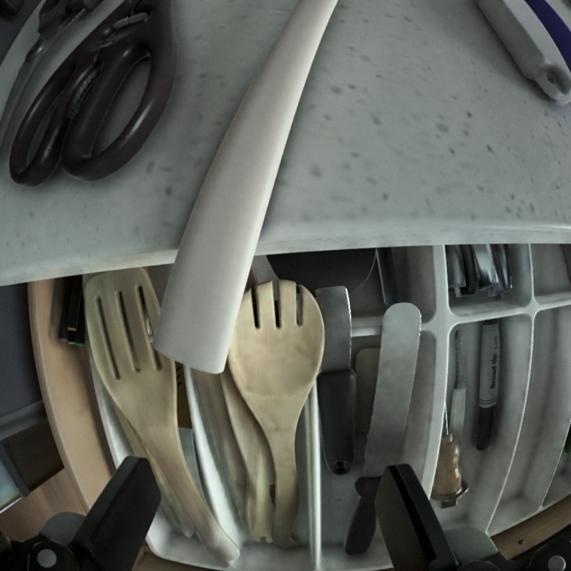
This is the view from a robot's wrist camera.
**Is the wooden slotted turner near 145,390 set back farther from the camera than the black scissors near 5,132? Reply YES or NO.**
YES

**What's the camera's distance to the wooden slotted spoon near 272,361 in inches? No need to be exact.**
about 7 in

**Please estimate how far the wooden slotted spoon near 272,361 lies from the wooden slotted turner near 145,390. Use inches. No need to be exact.**
about 4 in

**Camera distance of the kitchen scissors near 85,60 in inches? No need to be exact.**
about 3 in

**Need depth of pixel 261,1 from the camera. Use inches. No need to be exact.**
about 3 in

**Could you tell me how far apart the kitchen scissors near 85,60 and pixel 435,118 really are in inches? No need to be exact.**
about 6 in

**Find the distance between pixel 435,118 and the camera. Use inches. No need to be exact.**
about 3 in

